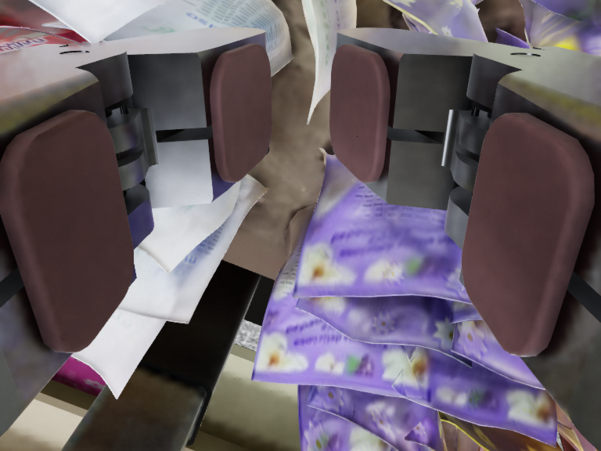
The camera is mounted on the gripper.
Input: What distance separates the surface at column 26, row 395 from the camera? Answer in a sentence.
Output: The distance from the camera to the surface at column 26, row 395 is 5.7 cm.
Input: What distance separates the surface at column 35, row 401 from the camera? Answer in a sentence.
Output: The distance from the camera to the surface at column 35, row 401 is 128.9 cm.
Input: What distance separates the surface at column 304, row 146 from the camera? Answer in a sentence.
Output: The distance from the camera to the surface at column 304, row 146 is 39.8 cm.
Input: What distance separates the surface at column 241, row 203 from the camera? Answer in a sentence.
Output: The distance from the camera to the surface at column 241, row 203 is 37.8 cm.
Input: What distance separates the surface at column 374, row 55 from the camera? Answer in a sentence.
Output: The distance from the camera to the surface at column 374, row 55 is 10.2 cm.
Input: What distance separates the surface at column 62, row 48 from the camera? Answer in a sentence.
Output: The distance from the camera to the surface at column 62, row 48 is 8.9 cm.
